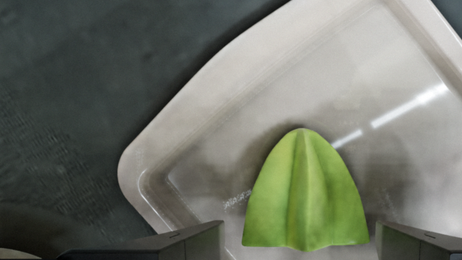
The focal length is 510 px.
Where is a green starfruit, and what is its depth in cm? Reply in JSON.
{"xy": [301, 189], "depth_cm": 18.9}
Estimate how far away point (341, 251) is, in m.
0.233
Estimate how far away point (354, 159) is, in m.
0.222
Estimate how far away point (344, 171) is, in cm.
20.2
